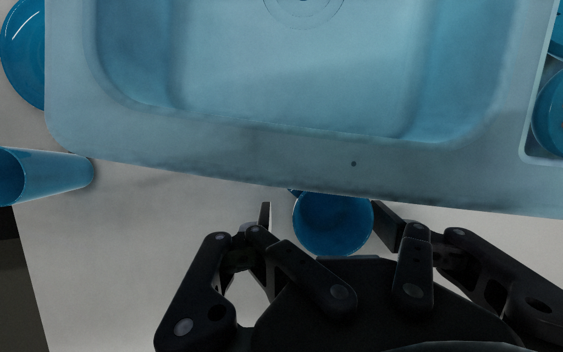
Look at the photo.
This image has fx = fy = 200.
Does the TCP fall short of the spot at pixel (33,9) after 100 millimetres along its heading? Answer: No
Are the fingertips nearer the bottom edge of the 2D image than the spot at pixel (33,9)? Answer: Yes
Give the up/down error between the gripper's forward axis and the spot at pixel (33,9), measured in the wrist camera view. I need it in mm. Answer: Up by 155 millimetres
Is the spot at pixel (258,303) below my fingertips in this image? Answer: Yes
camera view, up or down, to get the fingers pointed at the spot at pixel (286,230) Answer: Down
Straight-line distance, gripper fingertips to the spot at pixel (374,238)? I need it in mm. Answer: Approximately 67 millimetres
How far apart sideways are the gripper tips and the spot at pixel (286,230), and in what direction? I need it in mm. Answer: Left by 25 millimetres
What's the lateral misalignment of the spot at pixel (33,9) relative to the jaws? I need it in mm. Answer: Left by 235 millimetres
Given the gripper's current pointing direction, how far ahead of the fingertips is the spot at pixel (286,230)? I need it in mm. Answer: Approximately 10 millimetres
